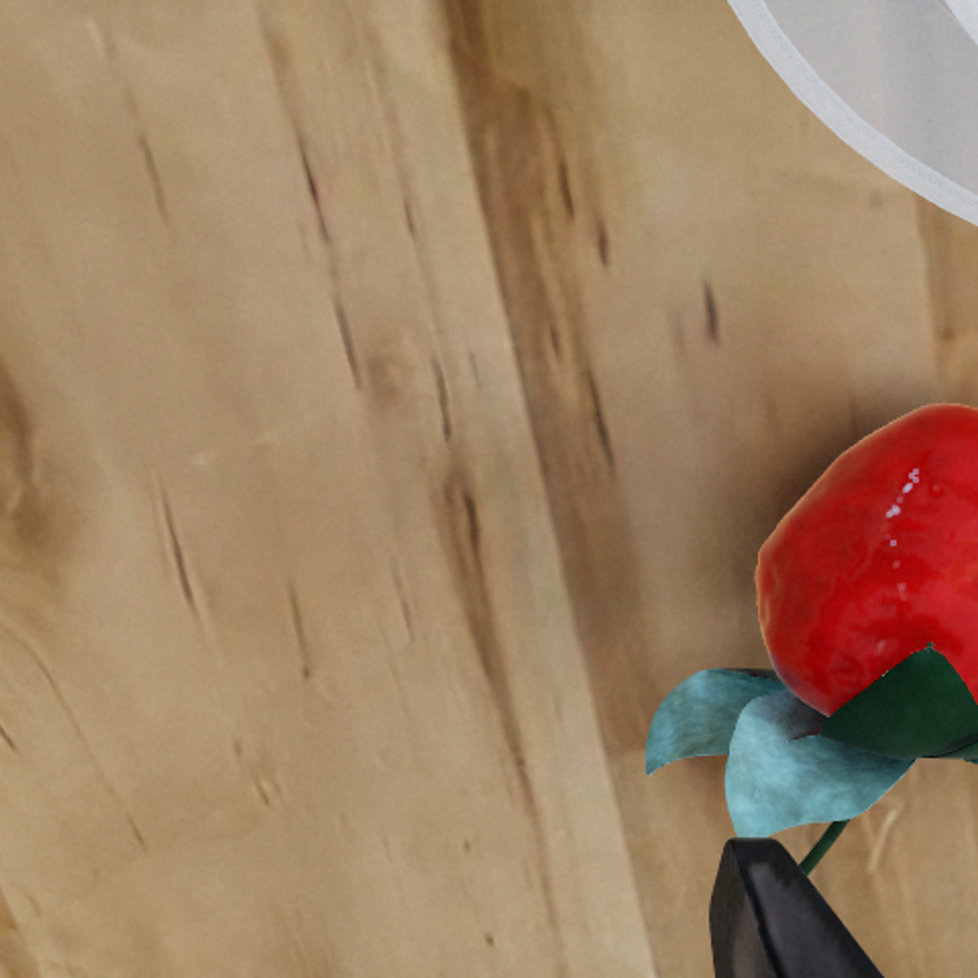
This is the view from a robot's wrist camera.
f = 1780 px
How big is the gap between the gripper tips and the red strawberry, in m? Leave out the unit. 0.083
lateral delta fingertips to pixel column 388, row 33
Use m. right 0.014
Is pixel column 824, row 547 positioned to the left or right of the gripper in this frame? right
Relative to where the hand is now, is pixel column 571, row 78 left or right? right
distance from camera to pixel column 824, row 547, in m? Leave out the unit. 0.181
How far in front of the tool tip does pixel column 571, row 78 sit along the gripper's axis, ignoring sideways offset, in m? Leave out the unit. 0.085
